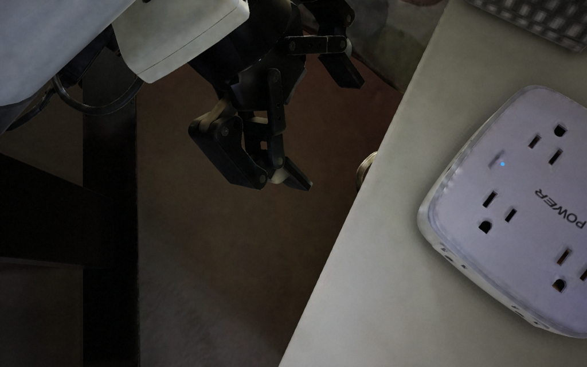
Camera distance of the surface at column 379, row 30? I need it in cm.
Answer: 81.2 centimetres.
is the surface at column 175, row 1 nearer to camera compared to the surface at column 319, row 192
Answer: Yep.
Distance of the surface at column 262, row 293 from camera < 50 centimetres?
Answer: Nope.
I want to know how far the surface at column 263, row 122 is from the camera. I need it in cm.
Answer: 43.0 centimetres.
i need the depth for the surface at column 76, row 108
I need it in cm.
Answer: 36.4 centimetres.
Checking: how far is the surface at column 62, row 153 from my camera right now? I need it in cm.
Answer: 110.3 centimetres.
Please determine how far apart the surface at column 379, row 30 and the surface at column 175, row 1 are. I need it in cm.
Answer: 54.5 centimetres.
